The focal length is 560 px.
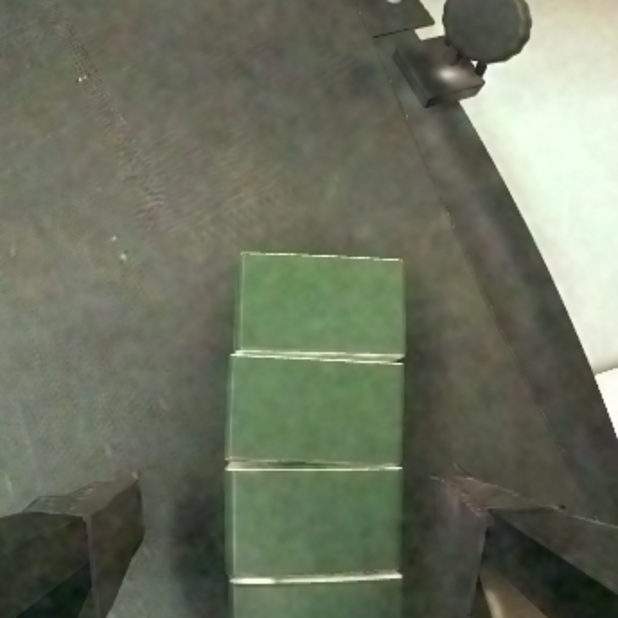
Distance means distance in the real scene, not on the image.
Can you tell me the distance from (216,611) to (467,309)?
110mm

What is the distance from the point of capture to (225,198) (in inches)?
6.11

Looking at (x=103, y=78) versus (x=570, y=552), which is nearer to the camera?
(x=570, y=552)

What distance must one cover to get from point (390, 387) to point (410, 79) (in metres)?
0.108

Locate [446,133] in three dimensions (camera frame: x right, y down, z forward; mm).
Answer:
(43, -57, 169)

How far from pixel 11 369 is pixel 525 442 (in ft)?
0.487

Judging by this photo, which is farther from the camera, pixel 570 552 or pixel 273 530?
pixel 273 530

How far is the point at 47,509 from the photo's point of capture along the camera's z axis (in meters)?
0.090

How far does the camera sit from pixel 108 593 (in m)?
0.094

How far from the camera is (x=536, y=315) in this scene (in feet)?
0.529

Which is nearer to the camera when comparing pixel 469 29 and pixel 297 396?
pixel 297 396

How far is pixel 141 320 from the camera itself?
0.146m

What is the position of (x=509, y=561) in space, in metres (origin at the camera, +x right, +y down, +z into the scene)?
(0.032, 0.039, 0.077)

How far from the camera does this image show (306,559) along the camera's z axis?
4.04 inches

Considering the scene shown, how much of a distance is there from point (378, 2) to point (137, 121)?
9.3 centimetres

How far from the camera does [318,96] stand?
0.543 ft

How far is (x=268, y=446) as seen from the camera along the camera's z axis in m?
0.106
